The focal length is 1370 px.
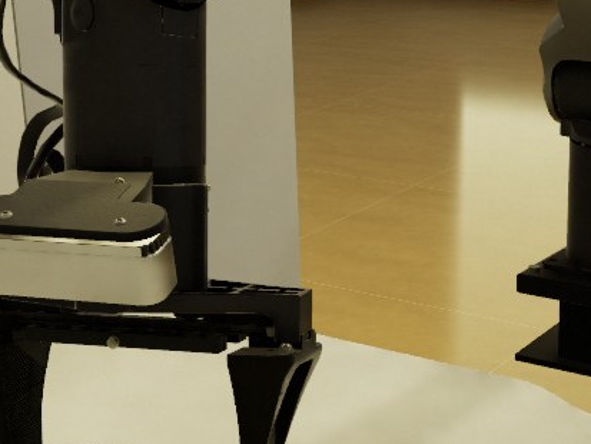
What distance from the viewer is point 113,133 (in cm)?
53.1

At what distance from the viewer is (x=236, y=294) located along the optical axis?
1.765ft

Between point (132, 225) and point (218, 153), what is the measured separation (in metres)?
1.004

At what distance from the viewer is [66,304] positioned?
0.547 metres

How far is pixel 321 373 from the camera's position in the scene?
79.0 centimetres

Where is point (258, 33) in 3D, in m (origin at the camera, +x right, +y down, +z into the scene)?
(-0.040, -0.203, 1.507)

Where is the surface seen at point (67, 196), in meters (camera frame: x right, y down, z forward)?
(-0.082, -0.009, 0.501)

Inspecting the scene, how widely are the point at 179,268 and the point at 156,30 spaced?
0.091 meters

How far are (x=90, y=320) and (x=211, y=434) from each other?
0.167 m

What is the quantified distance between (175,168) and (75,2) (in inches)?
2.91

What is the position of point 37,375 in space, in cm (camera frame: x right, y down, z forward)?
(-11.2, 6.7, 59.5)

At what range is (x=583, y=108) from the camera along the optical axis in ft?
2.934

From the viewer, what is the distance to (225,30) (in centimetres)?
145.7

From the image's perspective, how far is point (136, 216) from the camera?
1.577ft

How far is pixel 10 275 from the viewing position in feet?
1.596

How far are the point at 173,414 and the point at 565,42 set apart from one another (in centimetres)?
34.7

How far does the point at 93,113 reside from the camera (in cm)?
53.3
